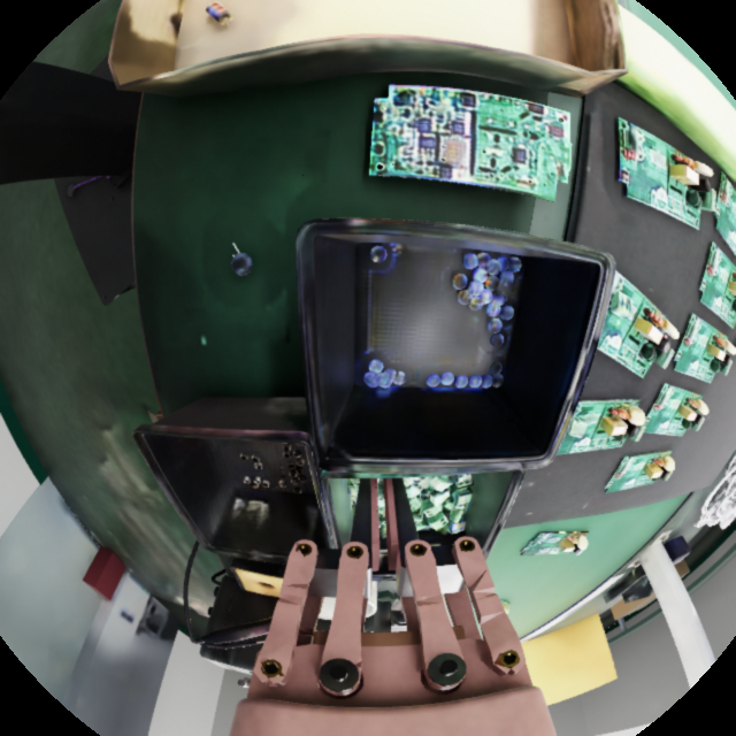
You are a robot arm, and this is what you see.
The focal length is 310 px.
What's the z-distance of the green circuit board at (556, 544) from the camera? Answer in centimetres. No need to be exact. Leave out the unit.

27

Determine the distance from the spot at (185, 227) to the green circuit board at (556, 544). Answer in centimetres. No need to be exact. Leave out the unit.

43

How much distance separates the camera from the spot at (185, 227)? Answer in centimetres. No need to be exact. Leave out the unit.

13

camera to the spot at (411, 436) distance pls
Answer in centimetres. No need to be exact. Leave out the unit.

14

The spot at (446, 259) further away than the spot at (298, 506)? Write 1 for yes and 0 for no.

0

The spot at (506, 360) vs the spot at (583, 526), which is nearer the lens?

spot at (506, 360)

